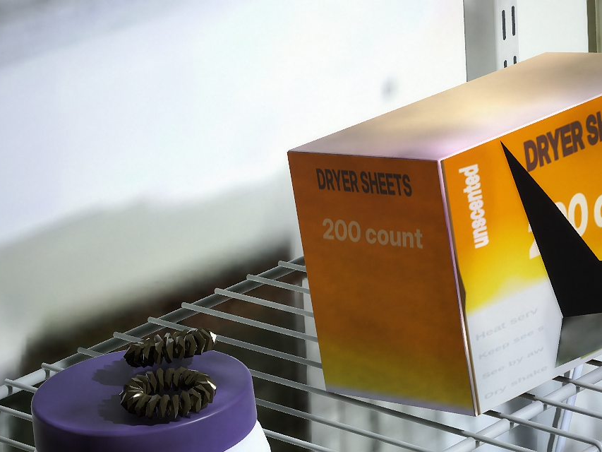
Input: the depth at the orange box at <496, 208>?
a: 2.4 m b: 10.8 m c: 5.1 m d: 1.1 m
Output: d
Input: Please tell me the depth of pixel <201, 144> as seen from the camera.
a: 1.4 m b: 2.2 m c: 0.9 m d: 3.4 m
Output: a
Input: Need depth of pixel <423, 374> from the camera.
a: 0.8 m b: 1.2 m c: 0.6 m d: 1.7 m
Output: b
